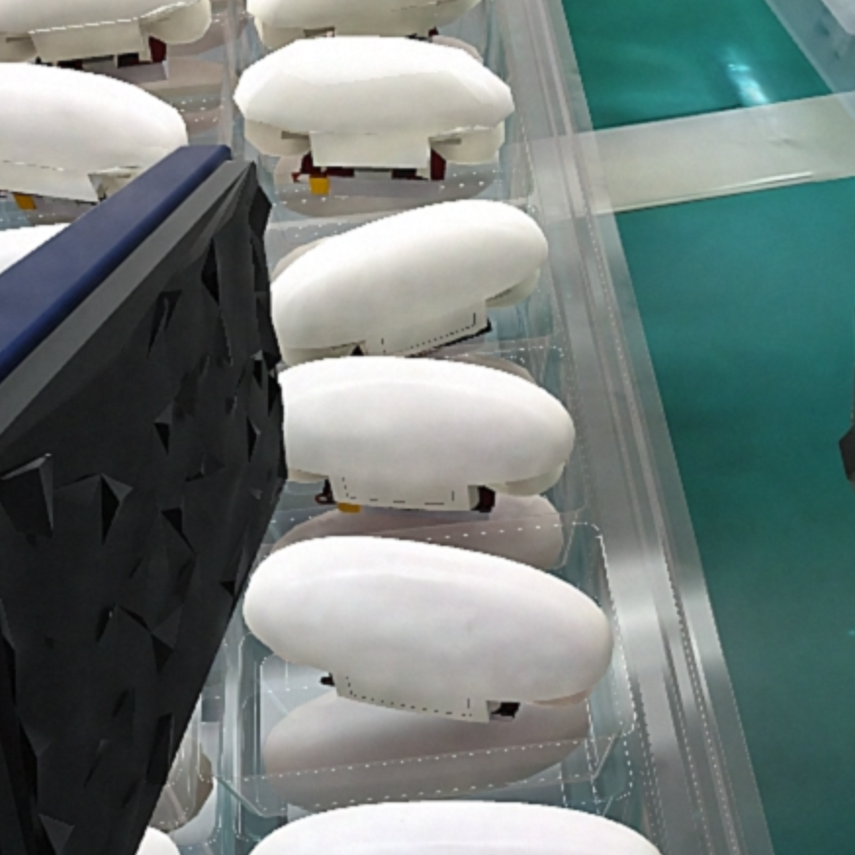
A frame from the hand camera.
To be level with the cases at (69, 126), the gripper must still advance 0.175 m.
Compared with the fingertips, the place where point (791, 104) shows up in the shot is higher.
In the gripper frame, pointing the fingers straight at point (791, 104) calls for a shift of 0.083 m right and 0.047 m down.
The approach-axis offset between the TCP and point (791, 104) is 0.337 m.
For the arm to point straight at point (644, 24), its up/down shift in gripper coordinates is 0.027 m down.
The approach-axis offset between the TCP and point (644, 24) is 0.380 m.
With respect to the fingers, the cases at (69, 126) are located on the left.
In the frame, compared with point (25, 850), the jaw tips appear higher.
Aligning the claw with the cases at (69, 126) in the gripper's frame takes 0.102 m left and 0.023 m down.
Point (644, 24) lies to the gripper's right.
